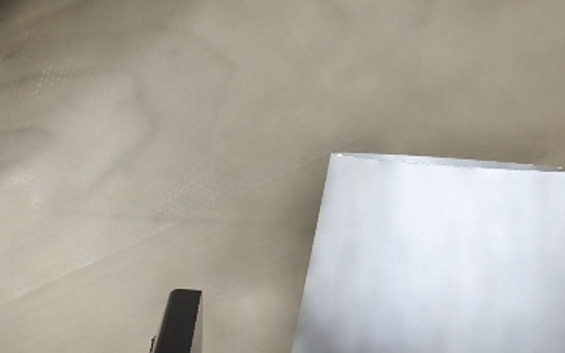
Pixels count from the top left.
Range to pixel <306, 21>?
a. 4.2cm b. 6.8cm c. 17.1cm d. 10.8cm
c. 17.1cm
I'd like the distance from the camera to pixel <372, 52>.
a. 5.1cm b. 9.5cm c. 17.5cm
c. 17.5cm
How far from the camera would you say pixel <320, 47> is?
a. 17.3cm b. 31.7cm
a. 17.3cm
